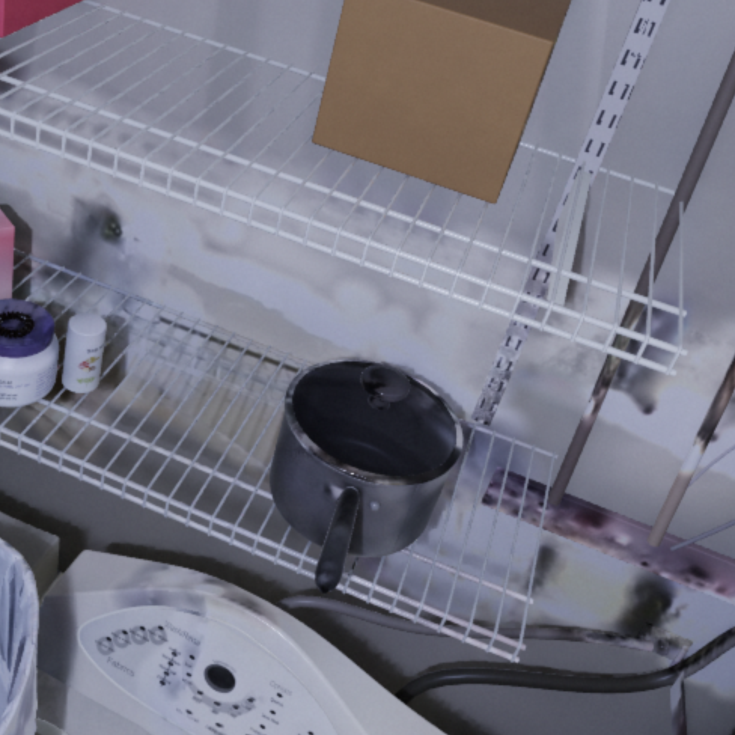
* **camera-to-pot lid at pixel (396, 431) distance:** 989 mm
* **depth reading for the box at pixel (434, 18):** 816 mm
* **range to the point at (680, 59):** 964 mm
* **viewer distance to the point at (36, 30):** 1125 mm
* **the point at (103, 48) depth value:** 1116 mm
* **the point at (603, 470) camera distance:** 1249 mm
